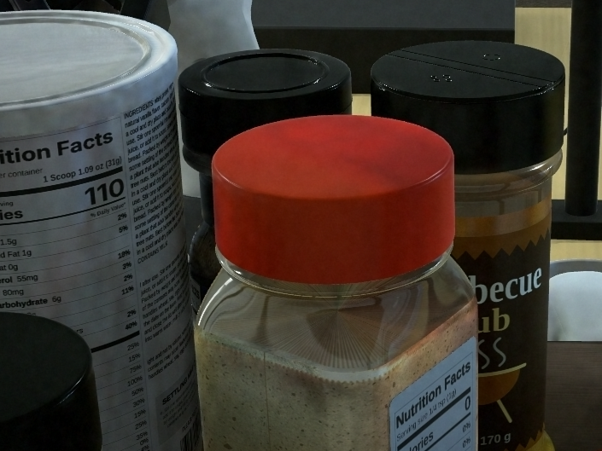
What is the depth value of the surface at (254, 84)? 432 mm
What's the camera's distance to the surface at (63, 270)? 411 mm
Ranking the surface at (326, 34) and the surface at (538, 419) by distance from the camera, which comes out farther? The surface at (326, 34)
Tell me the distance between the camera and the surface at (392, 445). 329 mm
